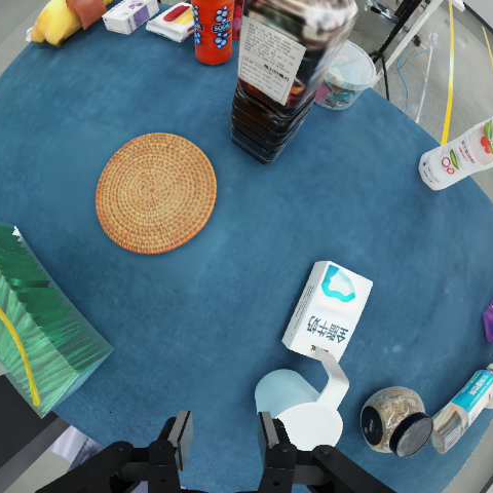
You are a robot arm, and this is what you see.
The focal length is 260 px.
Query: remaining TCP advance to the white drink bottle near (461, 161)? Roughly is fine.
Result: 0.08m ahead.
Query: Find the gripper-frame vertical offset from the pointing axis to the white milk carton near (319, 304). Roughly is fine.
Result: Move the gripper 0.06m up.
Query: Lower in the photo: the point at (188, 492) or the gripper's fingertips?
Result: The point at (188, 492) is lower in the photo.
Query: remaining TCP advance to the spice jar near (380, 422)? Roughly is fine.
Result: 0.11m ahead.
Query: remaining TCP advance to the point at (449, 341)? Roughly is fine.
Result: 0.18m ahead.
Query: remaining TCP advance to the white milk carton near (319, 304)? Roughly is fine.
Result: 0.12m ahead.
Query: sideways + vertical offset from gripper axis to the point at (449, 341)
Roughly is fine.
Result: Move 0.36m right and 0.03m down.
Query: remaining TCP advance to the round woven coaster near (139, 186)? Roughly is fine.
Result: 0.15m ahead.
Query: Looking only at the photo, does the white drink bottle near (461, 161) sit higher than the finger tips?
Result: Yes.
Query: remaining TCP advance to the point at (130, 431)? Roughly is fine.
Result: 0.16m ahead.
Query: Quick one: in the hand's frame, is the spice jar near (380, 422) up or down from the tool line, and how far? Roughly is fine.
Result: Move 0.10m down.
